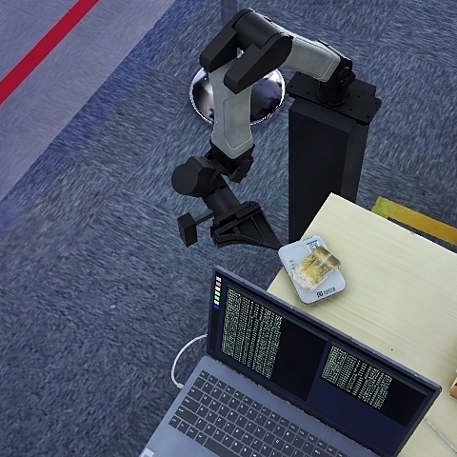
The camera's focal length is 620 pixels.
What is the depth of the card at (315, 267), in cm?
118.4
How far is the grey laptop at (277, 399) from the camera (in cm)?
100.3
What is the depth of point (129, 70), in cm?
240.6
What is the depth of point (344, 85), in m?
1.229
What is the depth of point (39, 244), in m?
2.060
